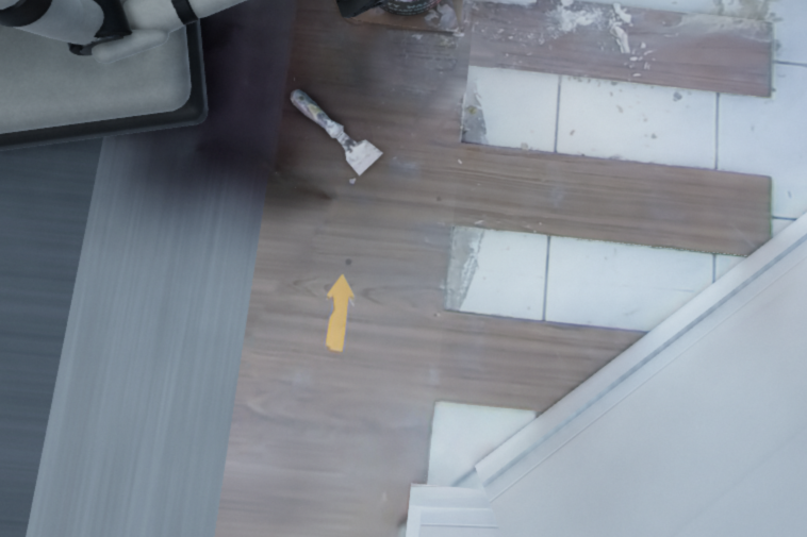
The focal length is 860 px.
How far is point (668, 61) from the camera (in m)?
1.622
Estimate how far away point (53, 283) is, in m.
1.476
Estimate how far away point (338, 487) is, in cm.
142.9
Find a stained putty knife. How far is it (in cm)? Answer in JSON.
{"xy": [362, 153], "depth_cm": 154.9}
